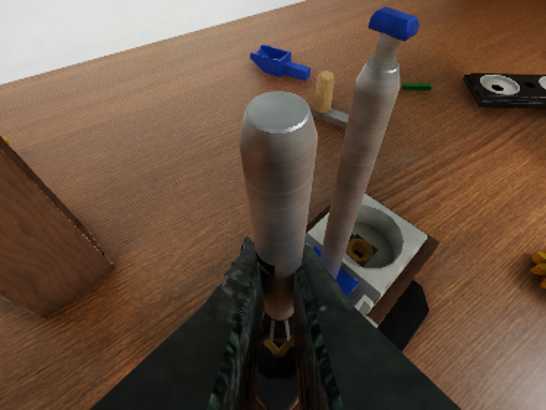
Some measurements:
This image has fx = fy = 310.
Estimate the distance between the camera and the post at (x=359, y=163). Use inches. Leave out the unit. 3.3
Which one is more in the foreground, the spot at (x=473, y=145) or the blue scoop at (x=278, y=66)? spot at (x=473, y=145)
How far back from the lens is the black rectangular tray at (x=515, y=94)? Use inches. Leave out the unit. 12.9
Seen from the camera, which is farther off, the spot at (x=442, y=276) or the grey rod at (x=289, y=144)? spot at (x=442, y=276)
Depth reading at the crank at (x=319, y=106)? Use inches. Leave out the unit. 12.7
